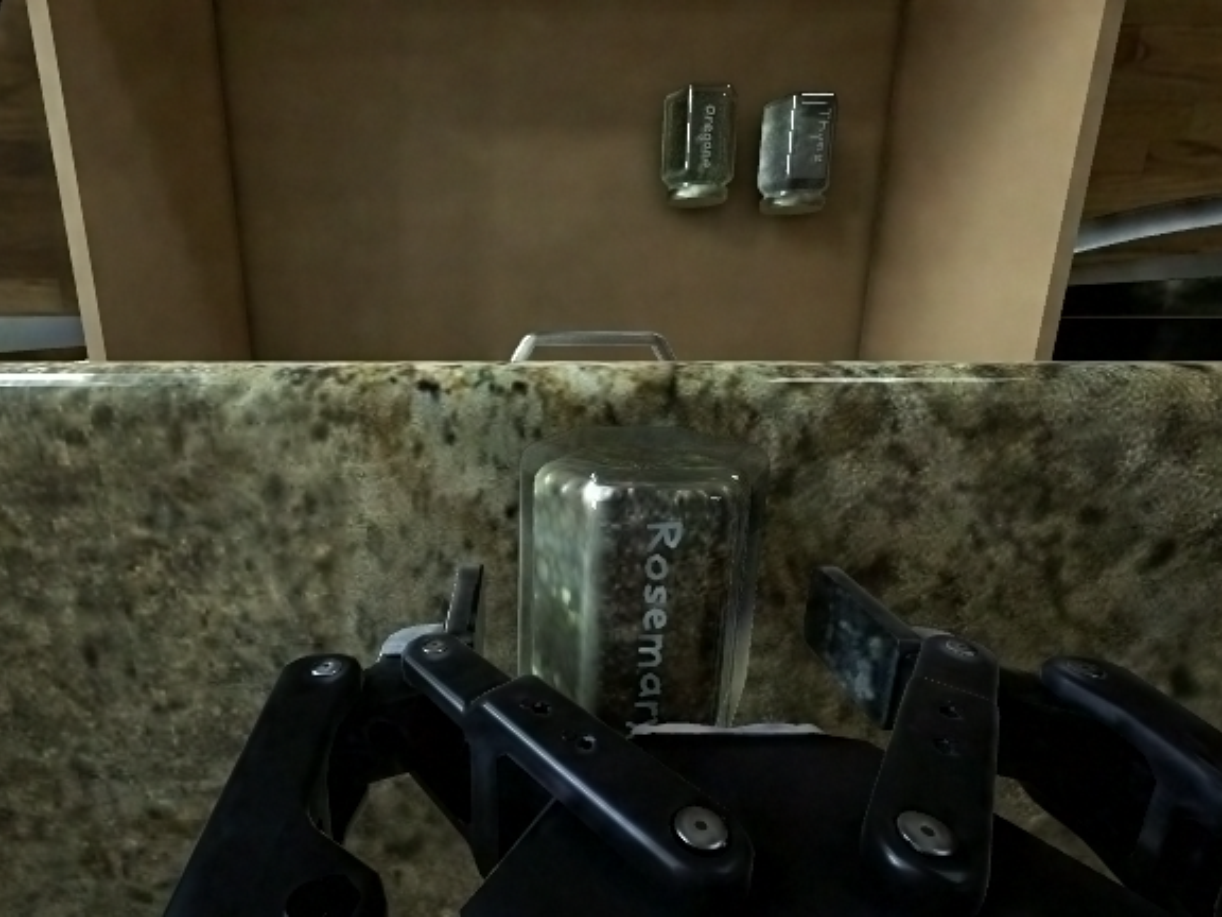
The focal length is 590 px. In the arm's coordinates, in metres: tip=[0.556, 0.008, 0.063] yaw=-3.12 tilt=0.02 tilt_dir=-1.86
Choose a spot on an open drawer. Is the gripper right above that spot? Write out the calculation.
Open drawer: pixel (578, 340)
Where the gripper would land: (625, 548)
Offset right in the image ~ -0.007 m
Offset up in the image ~ 0.062 m
Image right, in the arm's axes = (cos(yaw), sin(yaw)) = (cos(-3.12), sin(-3.12)) = (-1.000, -0.022)
Image up, in the arm's axes = (-sin(yaw), cos(yaw)) = (0.022, -1.000)
Move = offset right * image right + offset up * image up = -0.007 * (-1.000, -0.022) + 0.062 * (0.022, -1.000) = (0.008, -0.062) m
Target = tip + move = (0.556, 0.008) + (0.008, -0.062) = (0.564, -0.054) m
Distance to move = sqrt(0.008**2 + (-0.062)**2) = 0.063 m
Lined up (within 0.02 m)? 0.063 >= 0.02, so no
